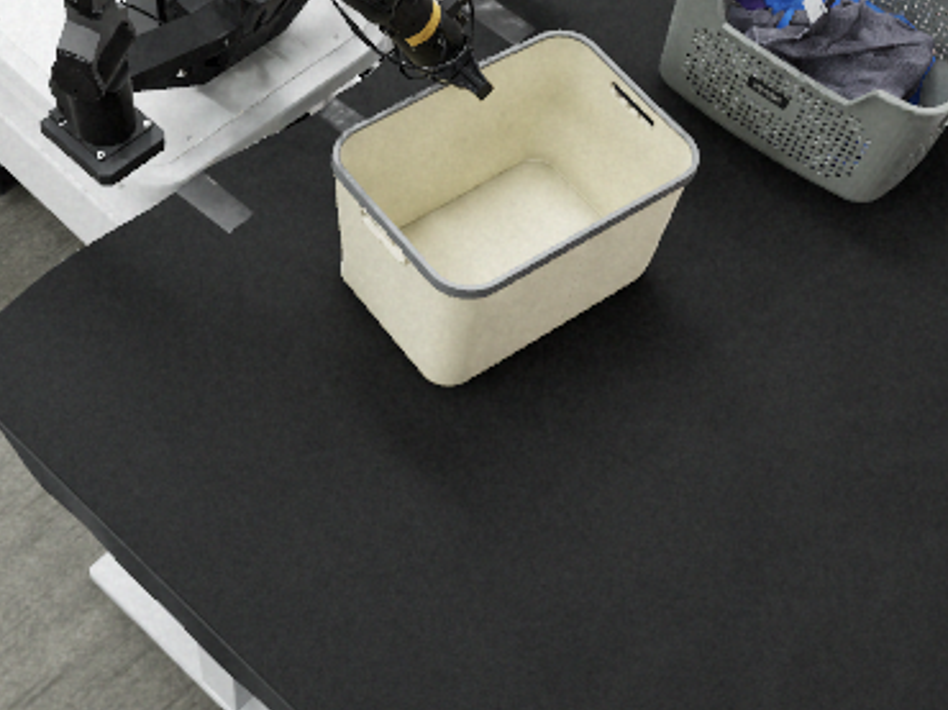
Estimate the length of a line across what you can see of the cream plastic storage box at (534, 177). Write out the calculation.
Actual size ≈ 39.2 cm
Edges: (351, 288), (656, 105)
Apparent size = √((656 - 351)² + (288 - 105)²) = 356 px
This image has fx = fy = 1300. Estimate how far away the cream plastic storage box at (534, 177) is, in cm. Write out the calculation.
Depth = focal length × actual size / apparent size = 1300 × 39.2 / 356 = 143.1 cm
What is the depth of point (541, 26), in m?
1.759
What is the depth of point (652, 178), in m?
1.470
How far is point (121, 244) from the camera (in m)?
1.506
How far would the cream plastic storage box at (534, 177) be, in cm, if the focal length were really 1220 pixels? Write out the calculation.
Depth = focal length × actual size / apparent size = 1220 × 39.2 / 356 = 134.3 cm
